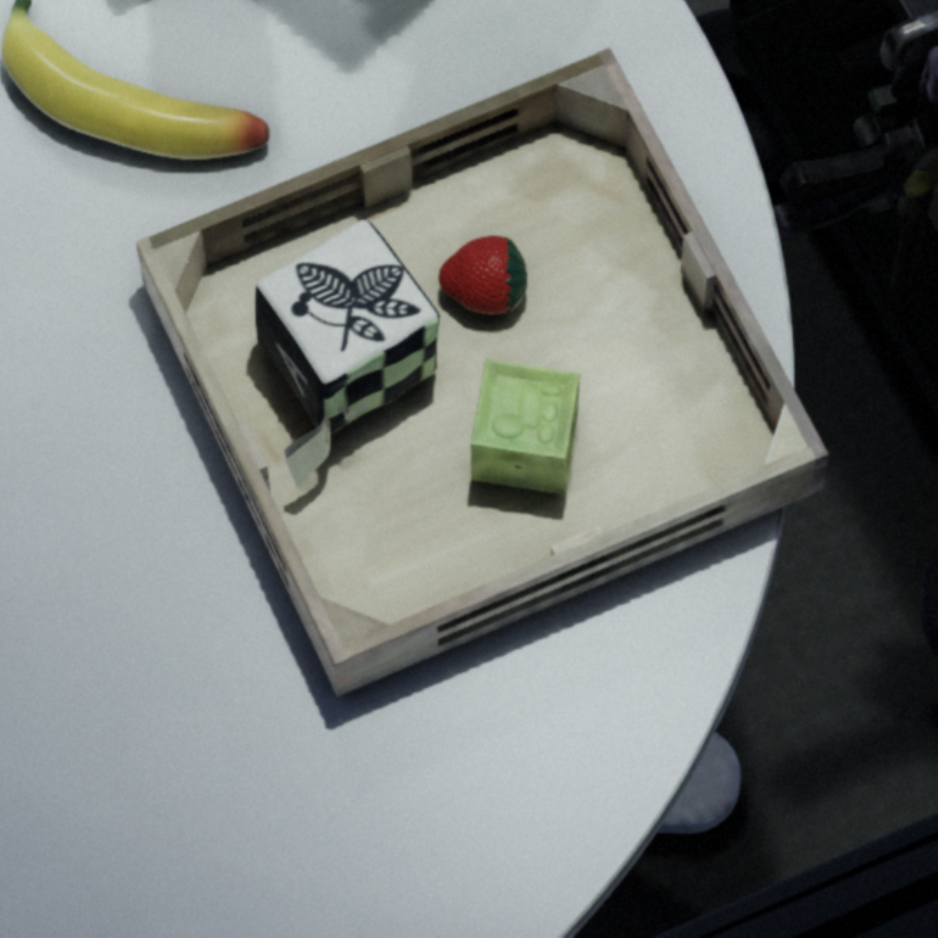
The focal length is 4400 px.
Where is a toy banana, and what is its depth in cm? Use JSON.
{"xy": [35, 71], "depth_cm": 258.1}
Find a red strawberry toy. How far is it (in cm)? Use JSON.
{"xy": [493, 267], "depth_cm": 249.5}
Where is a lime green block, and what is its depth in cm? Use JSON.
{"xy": [537, 410], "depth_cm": 244.3}
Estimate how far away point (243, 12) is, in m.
2.63
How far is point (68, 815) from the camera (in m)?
2.42
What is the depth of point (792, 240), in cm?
335.2
